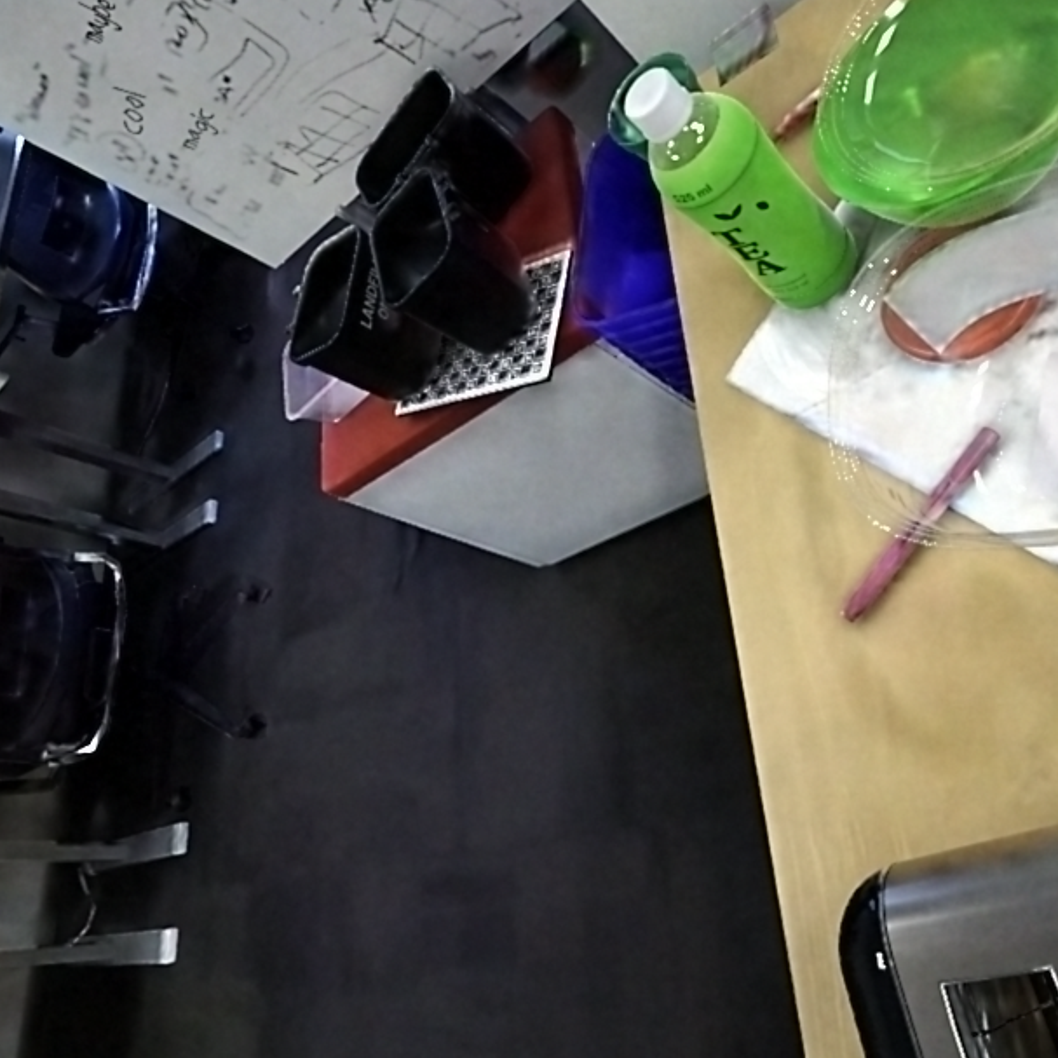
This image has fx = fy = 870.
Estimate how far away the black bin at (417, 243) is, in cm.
114.1
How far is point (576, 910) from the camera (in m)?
1.512
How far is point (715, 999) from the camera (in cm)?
130.4
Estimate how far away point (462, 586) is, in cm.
194.2
